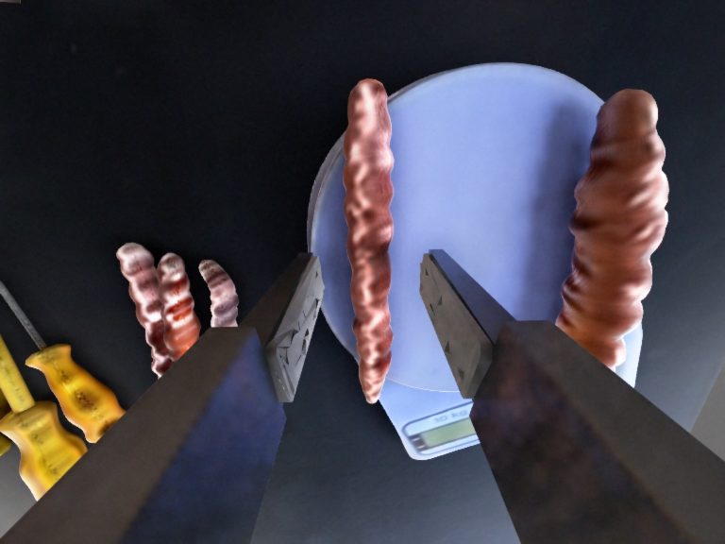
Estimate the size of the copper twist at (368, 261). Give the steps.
True size ≈ 12.1 cm
Edge pixels: (368, 78), (368, 402)
Size in the image = 402 - 78 = 324 px
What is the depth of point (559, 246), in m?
0.09
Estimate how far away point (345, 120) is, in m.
0.11
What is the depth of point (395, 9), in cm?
10.0
